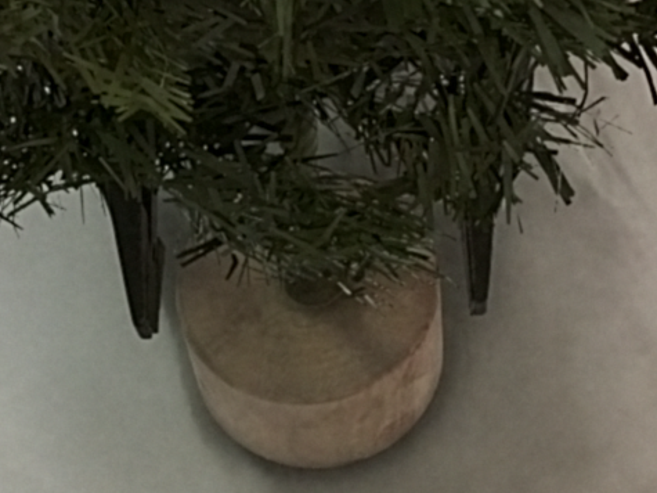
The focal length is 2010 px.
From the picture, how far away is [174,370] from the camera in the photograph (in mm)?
618

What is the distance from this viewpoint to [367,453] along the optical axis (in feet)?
1.96

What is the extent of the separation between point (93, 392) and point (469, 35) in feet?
0.94

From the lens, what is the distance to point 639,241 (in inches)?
24.74

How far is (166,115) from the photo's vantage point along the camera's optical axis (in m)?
0.31

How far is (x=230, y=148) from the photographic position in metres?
0.42

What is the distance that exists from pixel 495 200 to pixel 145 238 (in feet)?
0.79

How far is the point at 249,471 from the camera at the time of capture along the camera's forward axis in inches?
23.64

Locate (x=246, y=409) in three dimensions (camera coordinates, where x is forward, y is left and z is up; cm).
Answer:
(57.1, 2.3, -4.6)

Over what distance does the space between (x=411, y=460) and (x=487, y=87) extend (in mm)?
260

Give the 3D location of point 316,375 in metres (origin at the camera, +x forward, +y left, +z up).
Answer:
(0.561, 0.003, -0.036)

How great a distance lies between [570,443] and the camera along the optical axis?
0.60 m

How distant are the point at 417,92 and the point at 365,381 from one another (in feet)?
0.68

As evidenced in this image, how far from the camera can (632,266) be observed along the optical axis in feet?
2.05

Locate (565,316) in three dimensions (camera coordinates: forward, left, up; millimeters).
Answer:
(618, -72, -21)

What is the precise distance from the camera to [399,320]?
1.863ft
